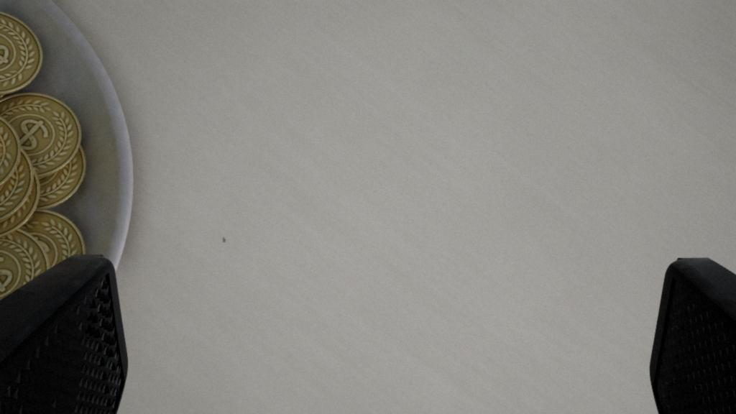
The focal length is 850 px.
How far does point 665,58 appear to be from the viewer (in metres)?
0.420

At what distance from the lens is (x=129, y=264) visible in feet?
0.961

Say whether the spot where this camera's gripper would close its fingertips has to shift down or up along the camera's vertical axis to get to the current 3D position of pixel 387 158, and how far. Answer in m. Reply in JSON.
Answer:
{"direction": "up", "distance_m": 0.035}

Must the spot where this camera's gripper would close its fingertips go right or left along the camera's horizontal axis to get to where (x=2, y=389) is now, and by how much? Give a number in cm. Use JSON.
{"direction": "left", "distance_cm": 4.1}

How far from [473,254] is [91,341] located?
0.782ft

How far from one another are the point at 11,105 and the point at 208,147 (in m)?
0.070

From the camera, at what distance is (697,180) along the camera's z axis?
0.394m

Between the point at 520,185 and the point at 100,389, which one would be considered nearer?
the point at 100,389

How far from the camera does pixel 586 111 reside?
38.9 cm

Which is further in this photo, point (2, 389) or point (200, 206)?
point (200, 206)

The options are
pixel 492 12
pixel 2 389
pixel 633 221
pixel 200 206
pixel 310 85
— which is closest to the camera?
pixel 2 389

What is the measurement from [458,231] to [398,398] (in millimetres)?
74

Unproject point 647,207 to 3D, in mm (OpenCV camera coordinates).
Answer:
(124, 0, 378)

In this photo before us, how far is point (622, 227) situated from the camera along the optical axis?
36.8 cm

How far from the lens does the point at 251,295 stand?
0.303 meters

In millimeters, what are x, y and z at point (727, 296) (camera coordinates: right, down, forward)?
(44, 11, 105)

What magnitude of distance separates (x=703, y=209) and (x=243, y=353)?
0.729 feet

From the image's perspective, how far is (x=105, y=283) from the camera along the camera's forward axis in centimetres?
11.8

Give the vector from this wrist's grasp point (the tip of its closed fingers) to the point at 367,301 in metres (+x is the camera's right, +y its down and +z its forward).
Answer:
(-0.003, 0.020, 0.191)

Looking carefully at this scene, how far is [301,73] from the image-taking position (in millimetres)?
348

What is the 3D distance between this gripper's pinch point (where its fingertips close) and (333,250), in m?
0.196

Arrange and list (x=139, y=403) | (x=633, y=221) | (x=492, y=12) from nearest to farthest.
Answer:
(x=139, y=403) < (x=633, y=221) < (x=492, y=12)

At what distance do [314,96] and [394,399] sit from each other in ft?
0.408

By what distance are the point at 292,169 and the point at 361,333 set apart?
0.068 metres

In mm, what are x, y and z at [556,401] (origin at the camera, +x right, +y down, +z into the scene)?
(72, 74, 324)

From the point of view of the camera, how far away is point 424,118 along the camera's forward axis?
1.176 feet

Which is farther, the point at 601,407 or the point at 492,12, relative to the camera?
the point at 492,12
